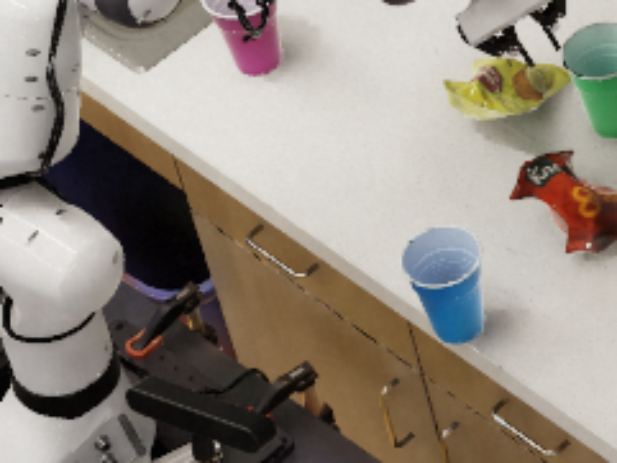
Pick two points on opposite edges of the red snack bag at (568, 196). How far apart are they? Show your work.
Real span ≈ 13.0 cm
Edges: (531, 161), (614, 240)
Span in the image = √((614 - 531)² + (240 - 161)²) = 115 px
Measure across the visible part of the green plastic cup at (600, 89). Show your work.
Real span ≈ 13.1 cm
Edges: (600, 23), (600, 134)
Span in the image = 134 - 23 = 111 px
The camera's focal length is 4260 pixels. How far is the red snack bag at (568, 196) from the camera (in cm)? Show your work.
Distance = focal length × real span / span in the image = 4260 × 13.0 / 115 = 481.6 cm
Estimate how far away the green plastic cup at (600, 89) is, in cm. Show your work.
Distance = focal length × real span / span in the image = 4260 × 13.1 / 111 = 502.8 cm
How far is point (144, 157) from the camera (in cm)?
527.2
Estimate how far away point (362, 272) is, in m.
4.879
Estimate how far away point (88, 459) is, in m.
4.621
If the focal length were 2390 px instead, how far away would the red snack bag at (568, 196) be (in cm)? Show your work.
Distance = focal length × real span / span in the image = 2390 × 13.0 / 115 = 270.2 cm
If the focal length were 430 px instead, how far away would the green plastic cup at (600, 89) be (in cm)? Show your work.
Distance = focal length × real span / span in the image = 430 × 13.1 / 111 = 50.7 cm
